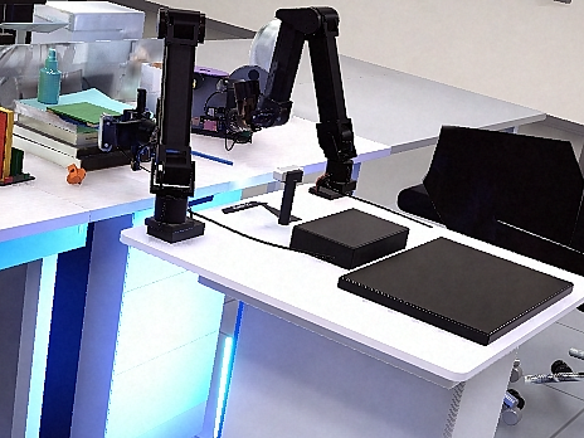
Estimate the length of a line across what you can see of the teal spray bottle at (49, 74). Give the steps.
True size ≈ 11.9 cm
Opposite edges: (47, 104), (52, 49)
Apparent size = sqrt((52 - 47)^2 + (104 - 49)^2) = 55 px
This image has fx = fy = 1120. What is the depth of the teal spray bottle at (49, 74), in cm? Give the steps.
Depth = focal length * true size / apparent size = 1120 * 11.9 / 55 = 242.3 cm
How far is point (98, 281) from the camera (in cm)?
246.4
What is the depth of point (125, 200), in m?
2.239
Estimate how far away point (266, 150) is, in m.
2.825
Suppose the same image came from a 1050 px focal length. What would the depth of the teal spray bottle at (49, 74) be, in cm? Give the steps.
Depth = focal length * true size / apparent size = 1050 * 11.9 / 55 = 227.2 cm
